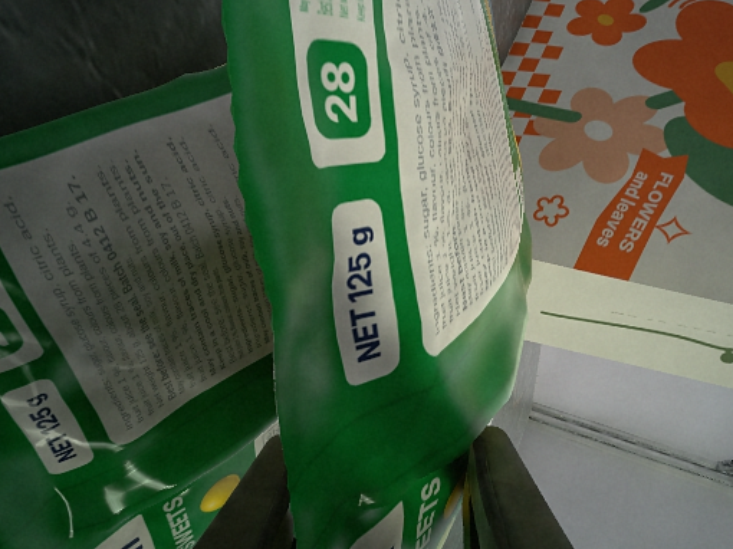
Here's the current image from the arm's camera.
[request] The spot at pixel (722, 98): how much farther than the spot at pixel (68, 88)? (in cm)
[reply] Taking the spot at pixel (68, 88) as the reference, the spot at pixel (722, 98) is farther away by 17.0 centimetres.
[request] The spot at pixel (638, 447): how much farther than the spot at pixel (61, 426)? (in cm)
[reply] Taking the spot at pixel (61, 426) as the reference, the spot at pixel (638, 447) is farther away by 95.3 centimetres.
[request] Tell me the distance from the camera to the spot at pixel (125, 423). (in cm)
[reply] The picture puts the spot at pixel (125, 423) at a depth of 10.9 centimetres.
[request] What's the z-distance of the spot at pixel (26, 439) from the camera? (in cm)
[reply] From the lens, the spot at pixel (26, 439) is about 9.7 centimetres away.
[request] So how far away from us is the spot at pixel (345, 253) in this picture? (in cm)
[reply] The camera's distance to the spot at pixel (345, 253) comes out to 6.2 centimetres.
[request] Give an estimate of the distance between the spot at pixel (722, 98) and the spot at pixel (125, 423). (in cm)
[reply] The 3D distance between the spot at pixel (722, 98) and the spot at pixel (125, 423) comes to 29.7 centimetres.
